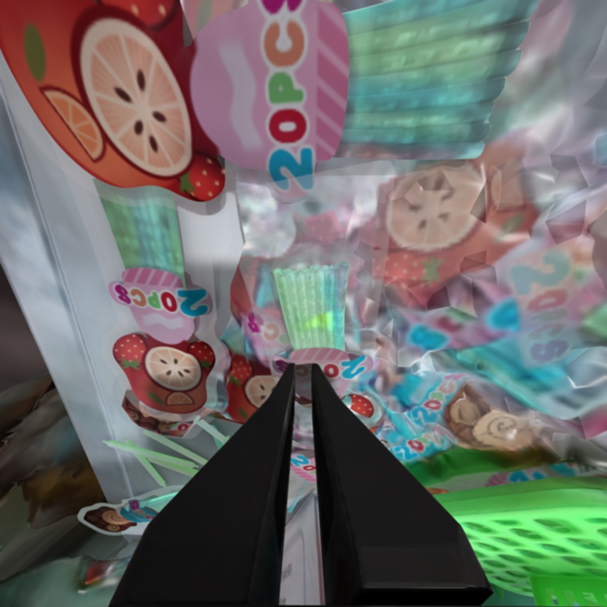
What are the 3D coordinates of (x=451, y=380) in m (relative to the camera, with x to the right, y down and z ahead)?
(0.082, 0.043, 0.114)

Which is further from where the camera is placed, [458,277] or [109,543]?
[109,543]

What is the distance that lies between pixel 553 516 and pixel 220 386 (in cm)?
17.6

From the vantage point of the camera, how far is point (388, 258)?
7.9 centimetres

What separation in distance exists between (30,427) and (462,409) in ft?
2.319

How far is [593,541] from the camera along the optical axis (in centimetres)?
9.8

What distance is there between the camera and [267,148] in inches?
2.54

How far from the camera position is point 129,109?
0.063 m

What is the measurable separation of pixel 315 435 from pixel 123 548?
38.3cm

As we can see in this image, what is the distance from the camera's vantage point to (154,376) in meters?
0.125

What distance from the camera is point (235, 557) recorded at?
0.030 meters

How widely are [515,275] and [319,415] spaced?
0.081 metres

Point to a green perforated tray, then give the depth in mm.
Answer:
(488, 492), 107 mm

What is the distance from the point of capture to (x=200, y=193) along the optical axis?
0.078 m

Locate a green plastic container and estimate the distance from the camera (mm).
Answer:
[584, 515], 87 mm

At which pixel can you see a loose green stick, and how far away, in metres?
(187, 463), 0.182 metres

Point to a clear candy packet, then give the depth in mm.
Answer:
[290,275], 76 mm

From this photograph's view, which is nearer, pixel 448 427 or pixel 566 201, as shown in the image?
pixel 566 201

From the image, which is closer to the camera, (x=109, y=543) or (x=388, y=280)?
(x=388, y=280)

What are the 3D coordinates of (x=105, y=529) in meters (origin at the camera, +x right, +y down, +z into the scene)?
(-0.224, 0.256, 0.232)

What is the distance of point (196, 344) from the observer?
4.65 inches
